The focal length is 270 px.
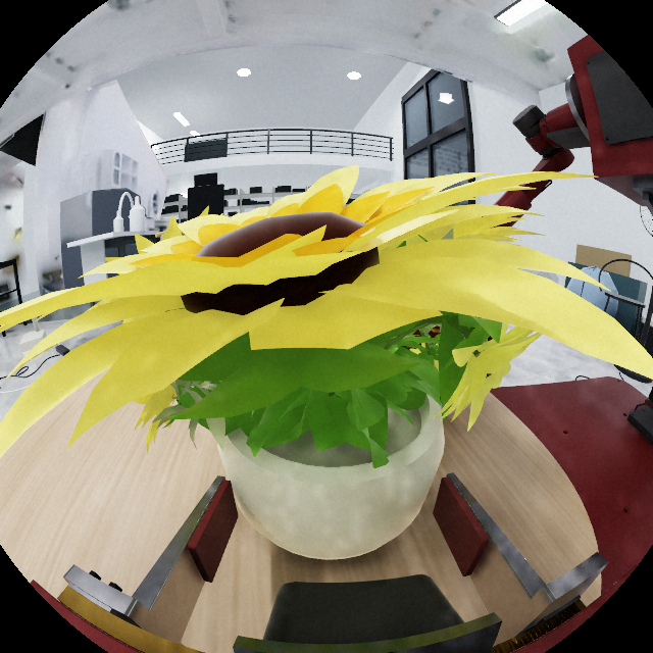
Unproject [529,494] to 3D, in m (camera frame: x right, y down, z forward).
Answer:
(0.134, 0.111, 0.119)

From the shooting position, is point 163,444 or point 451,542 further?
point 163,444

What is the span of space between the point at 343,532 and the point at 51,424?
0.286m

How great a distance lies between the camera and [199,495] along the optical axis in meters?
0.132

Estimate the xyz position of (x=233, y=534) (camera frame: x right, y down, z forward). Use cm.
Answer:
(-5.1, 11.3, 11.0)

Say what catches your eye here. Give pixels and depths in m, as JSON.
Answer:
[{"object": "potted sunflower plant", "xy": [338, 319], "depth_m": 0.022}]

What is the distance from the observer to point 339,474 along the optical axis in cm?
7.9

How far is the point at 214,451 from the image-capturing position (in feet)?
0.563

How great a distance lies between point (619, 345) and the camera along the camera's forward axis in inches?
0.43

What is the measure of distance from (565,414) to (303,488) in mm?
562

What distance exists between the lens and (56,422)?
0.519 feet

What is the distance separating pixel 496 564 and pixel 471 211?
10.0 centimetres

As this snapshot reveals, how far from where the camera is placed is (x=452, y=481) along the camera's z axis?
9.4 cm

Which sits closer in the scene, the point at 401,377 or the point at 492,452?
the point at 401,377

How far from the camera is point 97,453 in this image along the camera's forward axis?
14.3 cm

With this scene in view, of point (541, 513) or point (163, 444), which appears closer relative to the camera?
point (541, 513)

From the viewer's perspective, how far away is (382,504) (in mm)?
79

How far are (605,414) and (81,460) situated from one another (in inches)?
31.51
